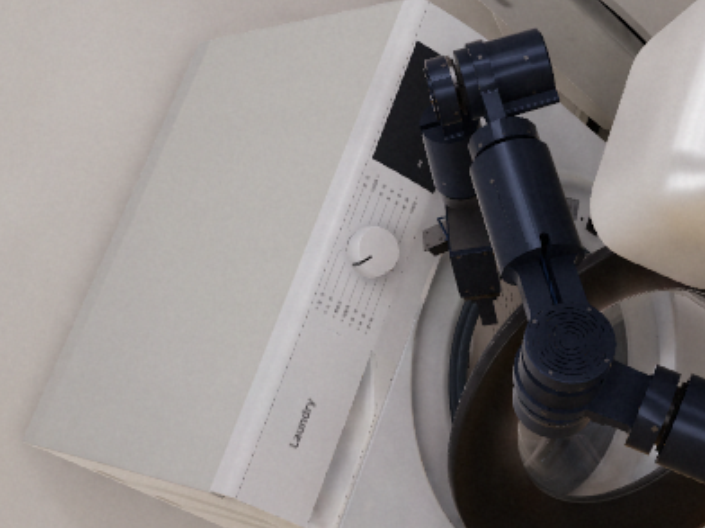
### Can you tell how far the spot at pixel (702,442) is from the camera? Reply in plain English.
Looks like 3.3 feet.

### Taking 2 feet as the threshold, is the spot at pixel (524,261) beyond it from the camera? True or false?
True.

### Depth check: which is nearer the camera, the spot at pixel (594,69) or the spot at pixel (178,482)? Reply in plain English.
The spot at pixel (178,482), it seems.

